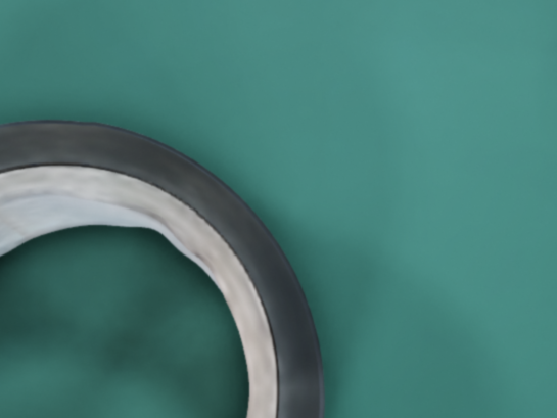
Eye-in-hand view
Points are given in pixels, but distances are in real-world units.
- Measure the spot at (5, 280) to the spot at (465, 368), straight line.
- Roughly 5.2 cm
- Measure the spot at (227, 262) to the spot at (265, 143), straight line.
- Roughly 2.5 cm
- Measure the spot at (195, 386) to the spot at (31, 415), straight line.
- Roughly 1.8 cm
- in the picture how much farther away the spot at (265, 143) is than the spot at (227, 262)
- Roughly 2.1 cm
